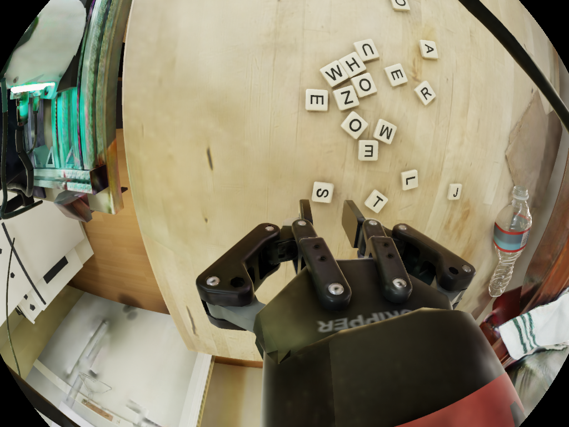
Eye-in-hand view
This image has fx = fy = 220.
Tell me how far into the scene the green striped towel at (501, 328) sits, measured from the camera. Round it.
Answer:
about 17 centimetres
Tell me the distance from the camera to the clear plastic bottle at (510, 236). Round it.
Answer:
about 19 centimetres
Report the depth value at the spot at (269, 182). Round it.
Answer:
about 21 centimetres
